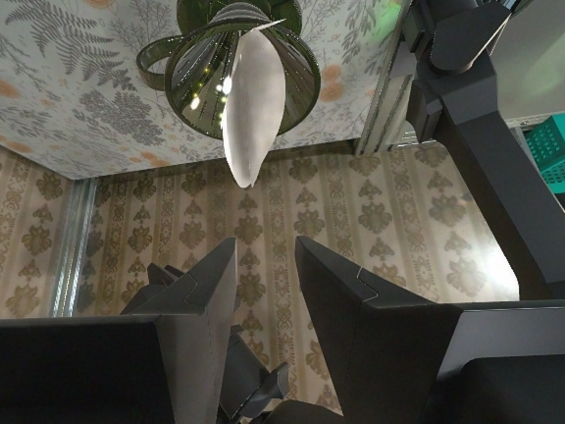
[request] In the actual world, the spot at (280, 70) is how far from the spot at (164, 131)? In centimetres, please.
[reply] 42.0 centimetres
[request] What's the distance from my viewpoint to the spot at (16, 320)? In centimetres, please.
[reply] 2.9 centimetres
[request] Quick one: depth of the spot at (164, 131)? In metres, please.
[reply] 0.462 metres
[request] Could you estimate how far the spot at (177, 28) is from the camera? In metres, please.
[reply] 0.292 metres
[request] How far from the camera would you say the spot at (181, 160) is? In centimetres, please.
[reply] 56.5 centimetres
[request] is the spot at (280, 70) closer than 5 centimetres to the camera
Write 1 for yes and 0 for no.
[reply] 0
